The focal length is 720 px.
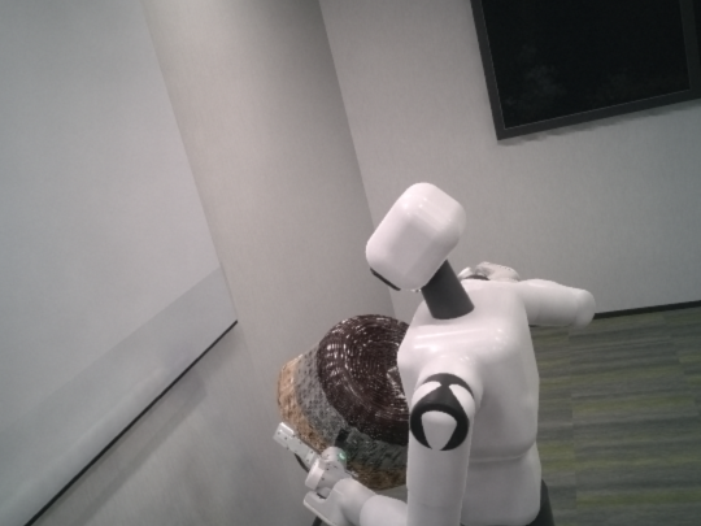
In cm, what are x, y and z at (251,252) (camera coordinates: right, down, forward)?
(-37.4, -3.9, 270.6)

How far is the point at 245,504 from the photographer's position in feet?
7.81

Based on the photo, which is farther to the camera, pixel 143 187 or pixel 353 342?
pixel 143 187

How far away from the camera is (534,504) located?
4.050ft

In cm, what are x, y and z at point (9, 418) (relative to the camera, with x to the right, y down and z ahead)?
(-70.6, 32.3, 147.9)

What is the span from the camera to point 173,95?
7.686 ft

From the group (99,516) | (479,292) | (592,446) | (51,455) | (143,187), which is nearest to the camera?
(479,292)

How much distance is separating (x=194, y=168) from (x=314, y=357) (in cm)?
93.1

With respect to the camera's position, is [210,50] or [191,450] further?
[210,50]

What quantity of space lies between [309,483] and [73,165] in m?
0.98

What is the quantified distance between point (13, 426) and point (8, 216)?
0.45 m

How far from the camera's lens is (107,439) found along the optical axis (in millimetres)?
1753

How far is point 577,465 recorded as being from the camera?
9.411 ft

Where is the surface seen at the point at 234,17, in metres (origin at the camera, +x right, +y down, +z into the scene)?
(-0.468, -0.987, 2.889)

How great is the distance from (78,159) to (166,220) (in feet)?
1.29

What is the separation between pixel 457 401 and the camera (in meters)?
1.01

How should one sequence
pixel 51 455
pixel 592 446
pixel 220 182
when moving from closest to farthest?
pixel 51 455, pixel 220 182, pixel 592 446

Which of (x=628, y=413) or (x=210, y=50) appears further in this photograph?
(x=628, y=413)

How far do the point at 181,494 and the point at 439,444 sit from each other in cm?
126.2

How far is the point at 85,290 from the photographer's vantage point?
1.76m

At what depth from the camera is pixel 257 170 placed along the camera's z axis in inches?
113.19

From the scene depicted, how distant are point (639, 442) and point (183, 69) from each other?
7.407 feet

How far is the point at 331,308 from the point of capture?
3.43 meters
